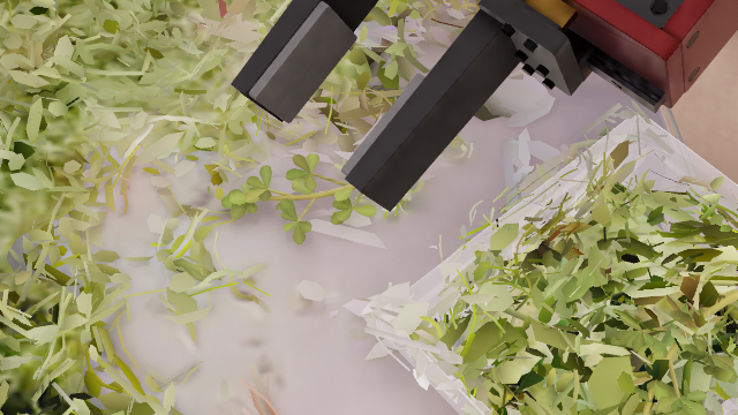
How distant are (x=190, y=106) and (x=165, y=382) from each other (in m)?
0.123

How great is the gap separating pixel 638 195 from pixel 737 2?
78 millimetres

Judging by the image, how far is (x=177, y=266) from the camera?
361mm

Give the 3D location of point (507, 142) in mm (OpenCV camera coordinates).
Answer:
(57, -27, 395)

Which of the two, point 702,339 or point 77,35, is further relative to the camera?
point 77,35

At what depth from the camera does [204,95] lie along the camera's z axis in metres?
0.409

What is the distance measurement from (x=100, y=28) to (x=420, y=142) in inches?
7.81

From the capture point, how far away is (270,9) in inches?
16.88

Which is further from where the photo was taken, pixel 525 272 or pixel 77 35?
pixel 77 35

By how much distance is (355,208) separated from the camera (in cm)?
37.3

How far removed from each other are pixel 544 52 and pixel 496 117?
0.140 meters

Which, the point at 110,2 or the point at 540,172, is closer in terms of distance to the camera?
the point at 540,172

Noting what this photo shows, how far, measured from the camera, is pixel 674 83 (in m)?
0.265

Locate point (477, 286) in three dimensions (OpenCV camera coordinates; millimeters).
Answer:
(36, 26, 313)

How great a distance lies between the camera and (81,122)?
1.307 feet

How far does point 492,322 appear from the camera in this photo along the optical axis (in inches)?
12.00

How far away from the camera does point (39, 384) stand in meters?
0.332
